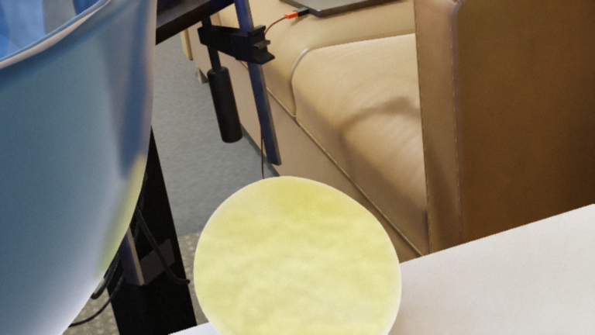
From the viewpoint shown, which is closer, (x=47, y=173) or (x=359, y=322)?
(x=47, y=173)

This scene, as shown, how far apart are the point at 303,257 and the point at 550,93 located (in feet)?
2.723

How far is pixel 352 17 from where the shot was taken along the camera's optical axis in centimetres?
181.0

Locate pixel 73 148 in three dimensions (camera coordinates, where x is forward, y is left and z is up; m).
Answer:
(0.123, 0.030, 0.003)

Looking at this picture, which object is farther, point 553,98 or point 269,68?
point 269,68

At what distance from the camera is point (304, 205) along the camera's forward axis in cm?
28.7

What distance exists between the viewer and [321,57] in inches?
64.48

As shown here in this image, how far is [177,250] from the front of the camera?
1056mm

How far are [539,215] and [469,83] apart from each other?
0.692ft

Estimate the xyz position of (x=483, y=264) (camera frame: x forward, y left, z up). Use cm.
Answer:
(35.7, -7.3, -3.8)

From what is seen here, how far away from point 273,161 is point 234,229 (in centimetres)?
74.8

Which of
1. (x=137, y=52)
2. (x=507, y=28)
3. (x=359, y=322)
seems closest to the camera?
(x=137, y=52)

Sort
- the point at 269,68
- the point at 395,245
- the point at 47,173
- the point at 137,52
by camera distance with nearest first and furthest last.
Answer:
the point at 47,173 → the point at 137,52 → the point at 395,245 → the point at 269,68

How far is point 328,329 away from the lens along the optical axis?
0.896ft

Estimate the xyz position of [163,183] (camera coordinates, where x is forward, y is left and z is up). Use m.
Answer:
(1.022, 0.151, -0.018)

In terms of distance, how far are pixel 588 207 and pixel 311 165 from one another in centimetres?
136.7

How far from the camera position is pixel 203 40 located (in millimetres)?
1024

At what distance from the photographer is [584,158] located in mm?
1095

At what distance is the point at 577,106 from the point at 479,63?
0.486 feet

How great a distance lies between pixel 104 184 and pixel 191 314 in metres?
0.981

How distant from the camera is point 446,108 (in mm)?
1039

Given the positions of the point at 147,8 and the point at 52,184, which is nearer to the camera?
the point at 52,184

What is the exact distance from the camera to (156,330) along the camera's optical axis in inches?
40.98
